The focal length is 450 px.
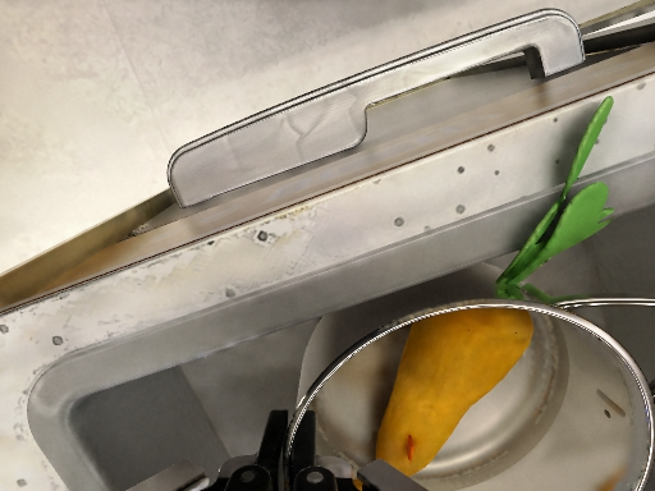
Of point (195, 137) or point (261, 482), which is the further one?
point (195, 137)

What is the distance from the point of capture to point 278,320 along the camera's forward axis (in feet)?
0.478

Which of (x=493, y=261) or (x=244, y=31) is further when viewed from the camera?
(x=244, y=31)

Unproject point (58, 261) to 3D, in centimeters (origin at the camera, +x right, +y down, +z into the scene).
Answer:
(-12.2, 0.7, 20.4)

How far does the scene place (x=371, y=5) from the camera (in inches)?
24.72

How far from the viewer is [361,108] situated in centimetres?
25.2

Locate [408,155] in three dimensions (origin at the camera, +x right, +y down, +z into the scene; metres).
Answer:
(0.030, -0.033, 0.166)

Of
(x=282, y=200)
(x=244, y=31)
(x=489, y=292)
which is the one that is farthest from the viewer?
(x=244, y=31)

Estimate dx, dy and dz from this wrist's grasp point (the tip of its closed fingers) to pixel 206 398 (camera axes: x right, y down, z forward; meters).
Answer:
(-0.050, 0.008, 0.062)

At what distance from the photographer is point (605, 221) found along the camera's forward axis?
0.138 meters

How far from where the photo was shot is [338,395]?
213 mm

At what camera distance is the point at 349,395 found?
21.3 cm

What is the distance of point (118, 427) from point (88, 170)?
62.4 cm

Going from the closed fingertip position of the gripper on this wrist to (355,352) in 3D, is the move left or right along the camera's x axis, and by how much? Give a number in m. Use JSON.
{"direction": "right", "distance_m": 0.021}

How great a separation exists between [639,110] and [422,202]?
6.5 centimetres

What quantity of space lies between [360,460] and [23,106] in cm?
72.4

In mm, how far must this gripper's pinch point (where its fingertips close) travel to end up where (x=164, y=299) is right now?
72

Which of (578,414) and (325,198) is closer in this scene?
(325,198)

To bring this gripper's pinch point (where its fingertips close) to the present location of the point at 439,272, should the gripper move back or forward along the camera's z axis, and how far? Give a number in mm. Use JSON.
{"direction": "back", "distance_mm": 34}

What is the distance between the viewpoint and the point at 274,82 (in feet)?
2.165

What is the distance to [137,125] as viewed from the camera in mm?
680

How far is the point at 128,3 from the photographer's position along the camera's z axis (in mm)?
629

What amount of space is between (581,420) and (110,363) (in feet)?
0.609

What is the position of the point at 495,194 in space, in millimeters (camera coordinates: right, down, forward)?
(50, -15, 135)

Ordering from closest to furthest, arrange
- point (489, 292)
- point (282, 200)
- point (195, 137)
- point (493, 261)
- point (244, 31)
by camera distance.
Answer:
point (489, 292) < point (282, 200) < point (493, 261) < point (244, 31) < point (195, 137)

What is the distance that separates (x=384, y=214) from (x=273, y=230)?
0.034 meters

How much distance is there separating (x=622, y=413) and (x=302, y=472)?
0.390ft
